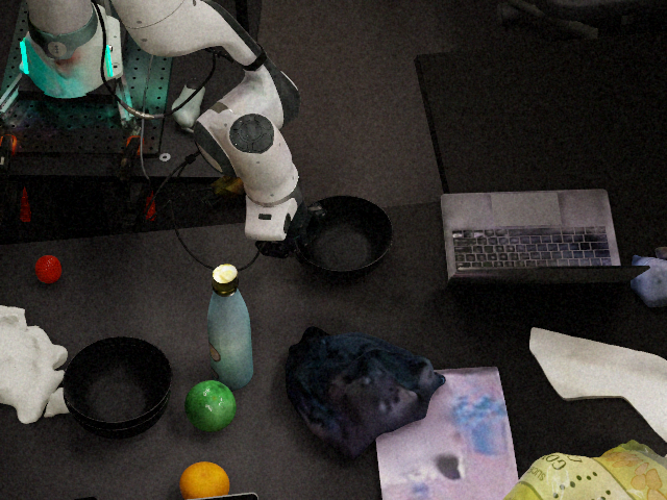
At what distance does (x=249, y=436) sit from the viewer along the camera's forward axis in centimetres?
286.4

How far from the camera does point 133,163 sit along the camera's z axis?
3163 mm

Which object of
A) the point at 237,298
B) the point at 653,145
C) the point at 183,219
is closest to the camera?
the point at 237,298

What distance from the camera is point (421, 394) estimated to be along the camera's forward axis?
2.818 metres

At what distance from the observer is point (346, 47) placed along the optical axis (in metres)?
4.547

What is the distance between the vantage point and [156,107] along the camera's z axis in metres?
3.236

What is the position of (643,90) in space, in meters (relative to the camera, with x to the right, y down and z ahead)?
(0.584, -0.301, 3.379)

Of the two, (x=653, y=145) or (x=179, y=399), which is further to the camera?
(x=653, y=145)

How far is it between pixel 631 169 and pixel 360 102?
128.0cm

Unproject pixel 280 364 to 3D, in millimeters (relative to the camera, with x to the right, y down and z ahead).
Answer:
(-87, 188, 2960)

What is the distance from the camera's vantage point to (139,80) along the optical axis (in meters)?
3.284

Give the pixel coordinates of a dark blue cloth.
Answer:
(367,381)

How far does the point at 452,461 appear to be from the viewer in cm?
281.1

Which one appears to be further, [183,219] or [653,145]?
[183,219]

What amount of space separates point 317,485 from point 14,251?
725 millimetres

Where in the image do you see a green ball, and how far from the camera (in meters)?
[207,410], 2.814 meters

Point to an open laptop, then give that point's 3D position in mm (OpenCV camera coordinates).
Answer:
(484, 240), at (262, -17, 3122)

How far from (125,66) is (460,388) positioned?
0.908m

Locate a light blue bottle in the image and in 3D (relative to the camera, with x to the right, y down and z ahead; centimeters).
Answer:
(230, 364), at (-16.4, 18.2, 286.5)

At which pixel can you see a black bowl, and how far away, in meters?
[125,431], 2.802 meters

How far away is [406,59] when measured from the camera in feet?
14.807

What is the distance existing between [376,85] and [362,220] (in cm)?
136.6
